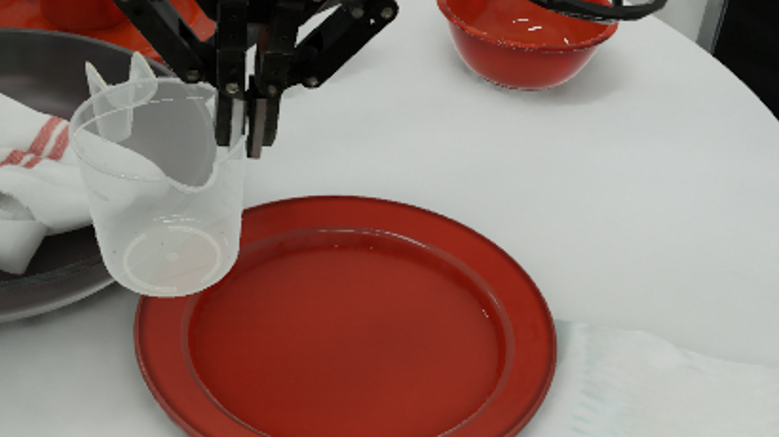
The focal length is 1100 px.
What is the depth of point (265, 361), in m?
0.667
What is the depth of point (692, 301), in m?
0.779
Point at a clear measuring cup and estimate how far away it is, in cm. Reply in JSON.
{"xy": [132, 181], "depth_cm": 49.3}
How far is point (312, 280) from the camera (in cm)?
73.3
